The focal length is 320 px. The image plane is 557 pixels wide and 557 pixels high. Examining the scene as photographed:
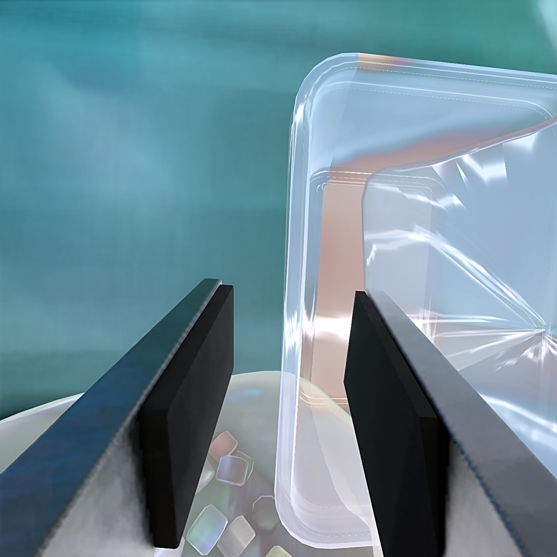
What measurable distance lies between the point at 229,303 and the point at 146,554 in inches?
1.63

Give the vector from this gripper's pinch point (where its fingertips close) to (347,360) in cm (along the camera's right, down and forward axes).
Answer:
(1.3, 0.7, -0.1)

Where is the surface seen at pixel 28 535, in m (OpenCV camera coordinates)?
(-0.017, 0.018, 0.022)

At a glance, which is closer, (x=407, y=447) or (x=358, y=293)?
(x=407, y=447)

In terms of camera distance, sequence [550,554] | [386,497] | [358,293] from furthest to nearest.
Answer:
1. [358,293]
2. [386,497]
3. [550,554]

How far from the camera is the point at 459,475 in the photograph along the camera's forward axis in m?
0.03

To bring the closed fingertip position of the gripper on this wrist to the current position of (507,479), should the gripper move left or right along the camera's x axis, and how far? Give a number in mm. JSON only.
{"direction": "right", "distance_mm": 17}

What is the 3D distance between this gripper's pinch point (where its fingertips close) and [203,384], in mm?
30

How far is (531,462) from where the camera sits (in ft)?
0.10

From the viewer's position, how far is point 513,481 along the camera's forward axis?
2.8cm

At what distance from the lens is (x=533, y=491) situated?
2.7 centimetres

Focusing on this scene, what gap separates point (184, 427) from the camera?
0.136 ft

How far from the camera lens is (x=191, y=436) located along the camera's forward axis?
45 millimetres

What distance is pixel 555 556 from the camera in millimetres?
22

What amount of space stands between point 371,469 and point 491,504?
28 mm

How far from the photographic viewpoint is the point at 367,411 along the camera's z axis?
0.06 metres

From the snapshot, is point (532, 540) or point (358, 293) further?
point (358, 293)

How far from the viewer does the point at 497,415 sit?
0.115 ft

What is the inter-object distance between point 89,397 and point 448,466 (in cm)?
3.9

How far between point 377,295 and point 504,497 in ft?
0.14

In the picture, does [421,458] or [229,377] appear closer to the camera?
[421,458]

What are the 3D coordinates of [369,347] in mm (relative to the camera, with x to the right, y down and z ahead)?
(16, 12, 56)

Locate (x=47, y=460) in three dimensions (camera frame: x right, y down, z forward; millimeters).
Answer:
(-20, 16, 27)

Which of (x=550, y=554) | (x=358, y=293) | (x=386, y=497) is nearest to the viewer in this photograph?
(x=550, y=554)

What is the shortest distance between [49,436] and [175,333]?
0.069 feet

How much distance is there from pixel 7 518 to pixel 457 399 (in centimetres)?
4.3
